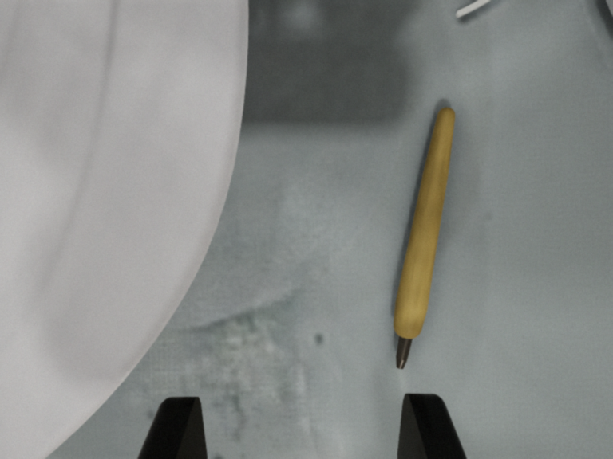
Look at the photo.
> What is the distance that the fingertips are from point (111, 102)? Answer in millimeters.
101
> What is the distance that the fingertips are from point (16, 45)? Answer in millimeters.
131
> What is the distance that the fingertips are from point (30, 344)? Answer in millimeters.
85
